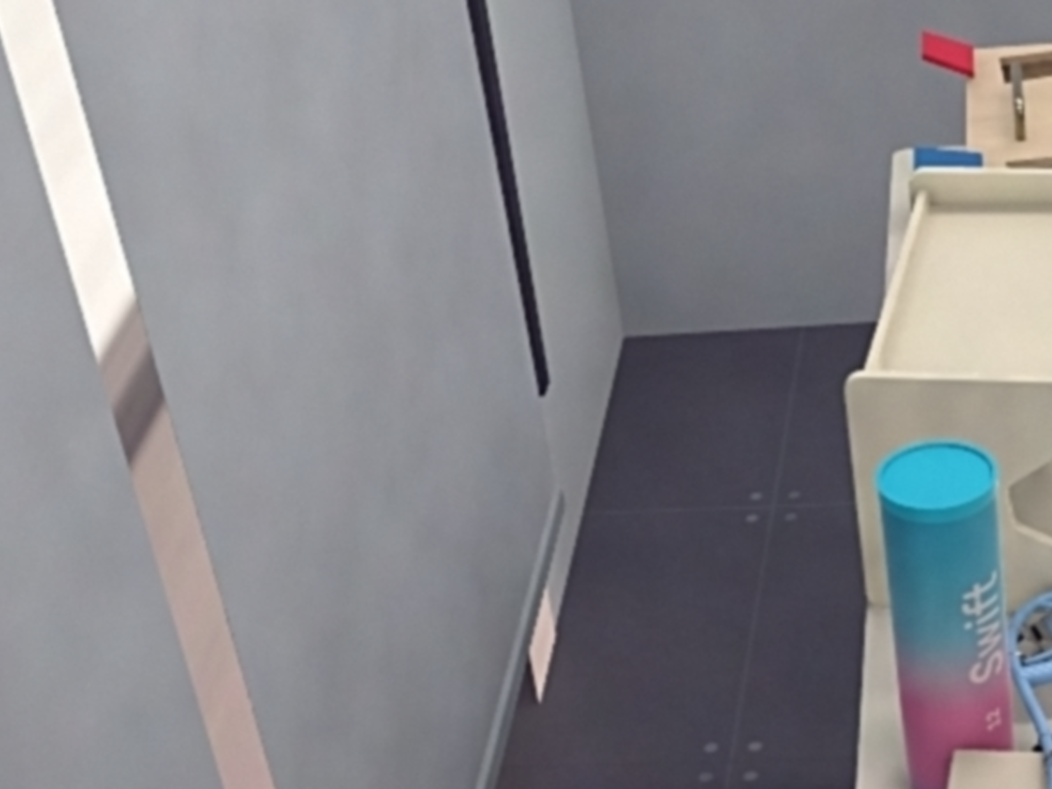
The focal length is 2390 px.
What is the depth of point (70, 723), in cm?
133.1
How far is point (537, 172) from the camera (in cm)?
292.8
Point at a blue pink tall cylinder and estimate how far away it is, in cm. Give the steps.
Position in the image: (960, 616)
Edge pixels: (894, 657), (1007, 649)
Size in pixels = √((1007 − 894)² + (657 − 649)²) = 113 px
Actual size ≈ 6.7 cm
Distance = focal length × actual size ÷ size in pixels = 2390 × 6.7 ÷ 113 = 141.7 cm
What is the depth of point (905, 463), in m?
1.383
